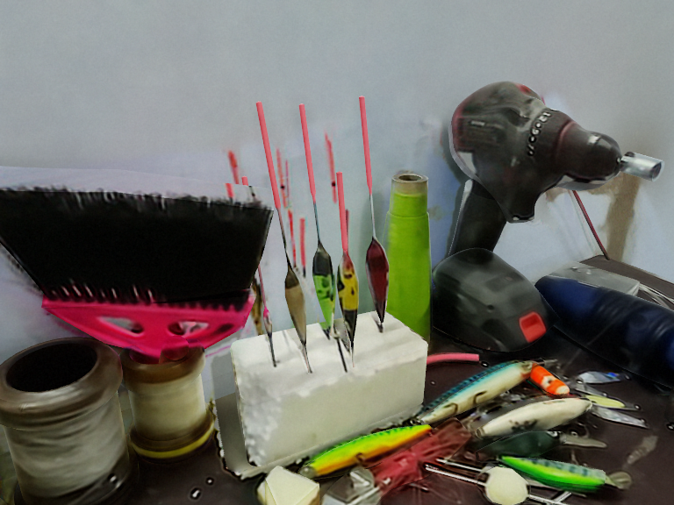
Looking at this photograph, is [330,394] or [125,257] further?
[330,394]

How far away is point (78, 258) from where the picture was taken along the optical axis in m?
0.364

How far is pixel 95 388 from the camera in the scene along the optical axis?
35.8 centimetres

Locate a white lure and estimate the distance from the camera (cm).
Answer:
(521,416), 44.7 cm

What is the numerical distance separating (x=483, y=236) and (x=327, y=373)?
216 mm

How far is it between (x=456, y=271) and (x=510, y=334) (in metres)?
0.074

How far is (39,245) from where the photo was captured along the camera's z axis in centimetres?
35.4

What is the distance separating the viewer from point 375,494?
397 mm

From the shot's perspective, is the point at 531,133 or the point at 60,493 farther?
the point at 531,133

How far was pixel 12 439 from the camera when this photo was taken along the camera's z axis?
1.176ft

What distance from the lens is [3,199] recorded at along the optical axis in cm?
32.6

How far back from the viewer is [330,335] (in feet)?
1.555

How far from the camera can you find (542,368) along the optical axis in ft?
1.672

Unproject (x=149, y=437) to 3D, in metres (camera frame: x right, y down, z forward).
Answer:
(-0.134, 0.132, 0.429)

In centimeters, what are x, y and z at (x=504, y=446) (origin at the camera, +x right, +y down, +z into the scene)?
(11.9, 13.8, 42.6)

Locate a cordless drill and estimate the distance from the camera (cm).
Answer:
(509, 182), 50.0 cm

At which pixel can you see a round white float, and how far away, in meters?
(503,482), 0.388 meters

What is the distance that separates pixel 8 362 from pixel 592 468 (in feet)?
1.273

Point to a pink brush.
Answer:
(188, 276)

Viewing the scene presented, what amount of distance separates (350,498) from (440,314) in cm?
21.7

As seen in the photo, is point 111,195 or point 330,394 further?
point 330,394
